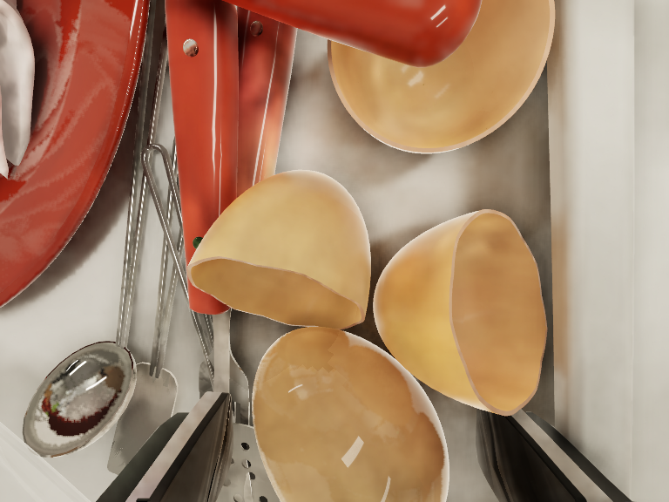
What's the z-distance of the ladle at x=72, y=408 from the camera? In meters, please. Format: JSON

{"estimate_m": 0.122}

Along the viewing direction, how far away is the orange eggshell at x=496, y=316? In meters, please. Format: JSON

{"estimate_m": 0.094}

distance from camera to point x=527, y=54? In meters, please. Format: JSON

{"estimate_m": 0.071}

